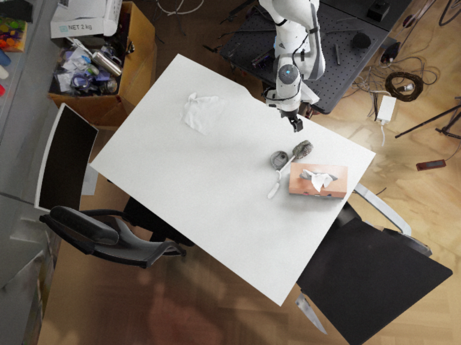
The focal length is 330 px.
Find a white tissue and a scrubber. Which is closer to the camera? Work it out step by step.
White tissue: at (204, 118), depth ≈ 173.5 cm
Scrubber: at (302, 148), depth ≈ 154.1 cm
Compare the depths: 154.1 < 173.5
Closer to the camera: scrubber
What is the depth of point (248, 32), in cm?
182.0
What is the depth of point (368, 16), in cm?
172.7
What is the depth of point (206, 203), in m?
1.59
